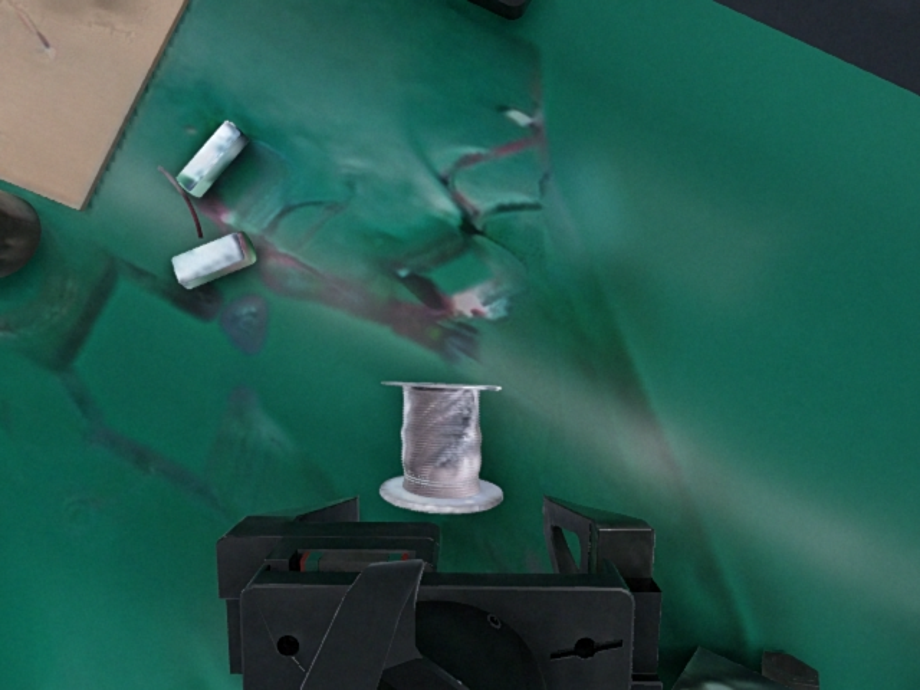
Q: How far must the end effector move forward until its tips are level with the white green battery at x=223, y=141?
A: roughly 5.7 cm
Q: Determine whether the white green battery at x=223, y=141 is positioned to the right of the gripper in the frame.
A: no
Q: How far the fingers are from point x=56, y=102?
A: roughly 36.6 cm
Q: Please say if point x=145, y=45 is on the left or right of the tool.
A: left
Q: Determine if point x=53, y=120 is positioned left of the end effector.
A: yes
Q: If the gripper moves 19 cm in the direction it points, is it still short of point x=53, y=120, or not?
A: no
